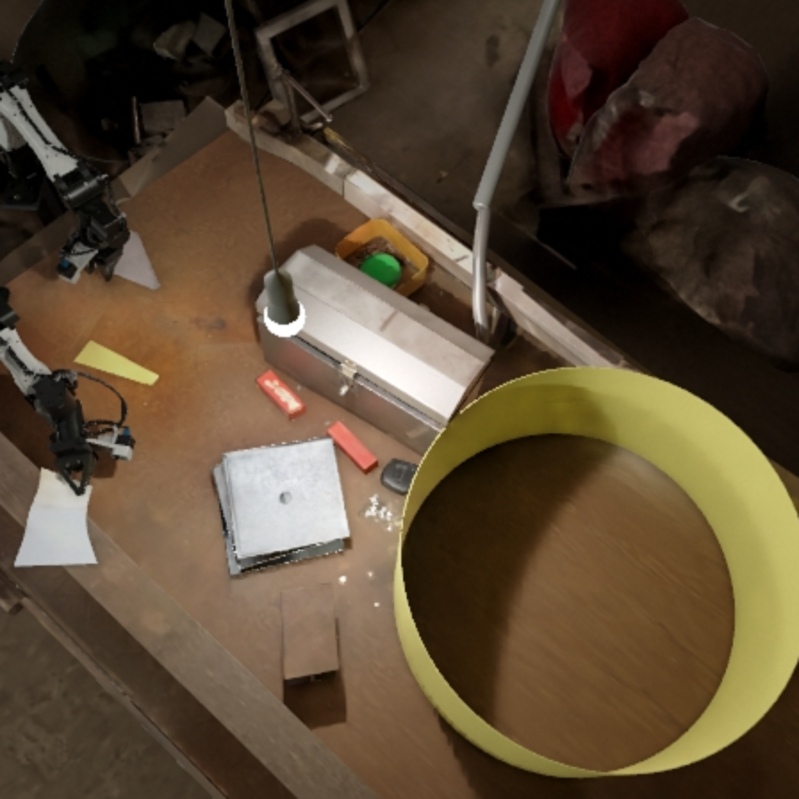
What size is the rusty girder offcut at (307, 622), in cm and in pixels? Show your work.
Actual span: about 17.4 cm
Opposite edges: (305, 587), (312, 680)
Span in pixels = sqrt((312 - 305)^2 + (680 - 587)^2) = 93 px
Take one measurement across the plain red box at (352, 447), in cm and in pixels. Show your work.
Actual span: about 13.4 cm
Opposite edges: (330, 426), (373, 468)
Span in pixels = sqrt((373 - 330)^2 + (468 - 426)^2) = 60 px
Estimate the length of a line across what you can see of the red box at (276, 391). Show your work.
Actual span: about 12.3 cm
Opposite edges: (261, 376), (300, 415)
Span in pixels = sqrt((300 - 261)^2 + (415 - 376)^2) = 55 px
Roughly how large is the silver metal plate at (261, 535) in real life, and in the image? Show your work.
Actual span: about 23.3 cm
Opposite edges: (230, 506), (342, 487)
Span in pixels = sqrt((342 - 230)^2 + (506 - 487)^2) = 114 px
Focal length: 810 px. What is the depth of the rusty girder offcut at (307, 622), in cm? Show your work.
Distance = focal length * actual span / span in pixels = 810 * 17.4 / 93 = 151.5 cm
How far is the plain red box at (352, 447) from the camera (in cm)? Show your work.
Distance = focal length * actual span / span in pixels = 810 * 13.4 / 60 = 180.9 cm
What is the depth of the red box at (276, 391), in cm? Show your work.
Distance = focal length * actual span / span in pixels = 810 * 12.3 / 55 = 181.1 cm
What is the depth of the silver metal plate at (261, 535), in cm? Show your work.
Distance = focal length * actual span / span in pixels = 810 * 23.3 / 114 = 165.6 cm
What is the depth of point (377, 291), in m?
1.686
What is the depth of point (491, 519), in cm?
177.3
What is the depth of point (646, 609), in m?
1.731
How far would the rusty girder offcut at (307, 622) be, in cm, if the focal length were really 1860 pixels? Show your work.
Distance = focal length * actual span / span in pixels = 1860 * 17.4 / 93 = 348.0 cm
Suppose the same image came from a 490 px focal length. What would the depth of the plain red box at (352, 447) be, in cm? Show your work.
Distance = focal length * actual span / span in pixels = 490 * 13.4 / 60 = 109.4 cm
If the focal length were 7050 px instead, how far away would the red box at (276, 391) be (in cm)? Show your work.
Distance = focal length * actual span / span in pixels = 7050 * 12.3 / 55 = 1576.6 cm
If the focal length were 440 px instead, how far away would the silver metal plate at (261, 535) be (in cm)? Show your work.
Distance = focal length * actual span / span in pixels = 440 * 23.3 / 114 = 89.9 cm
